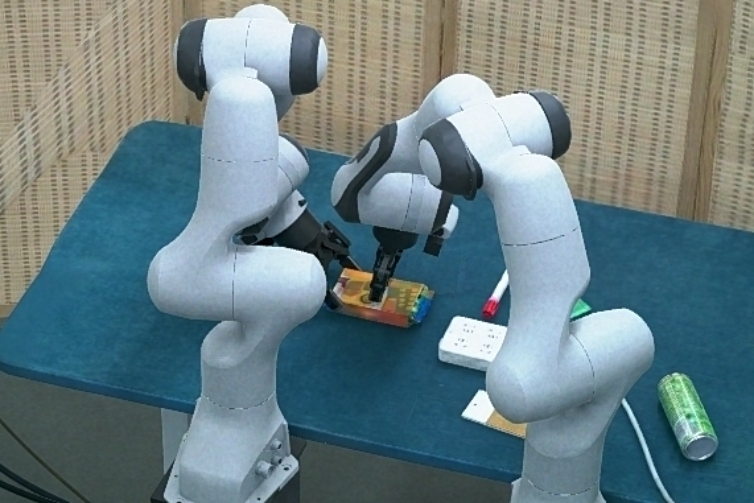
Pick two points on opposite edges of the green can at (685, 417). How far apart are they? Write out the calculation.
Physical size ~ 5.6 cm
Endpoints: (670, 424), (704, 409)
Size in pixels = sqrt((704 - 670)**2 + (424 - 409)**2) = 37 px
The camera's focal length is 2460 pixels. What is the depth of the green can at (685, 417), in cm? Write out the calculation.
Depth = focal length * physical size / size in pixels = 2460 * 5.6 / 37 = 372.3 cm
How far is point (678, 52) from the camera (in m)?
4.400
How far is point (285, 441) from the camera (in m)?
3.700
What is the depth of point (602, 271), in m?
4.115
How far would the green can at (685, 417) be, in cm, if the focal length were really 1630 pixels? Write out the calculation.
Depth = focal length * physical size / size in pixels = 1630 * 5.6 / 37 = 246.7 cm
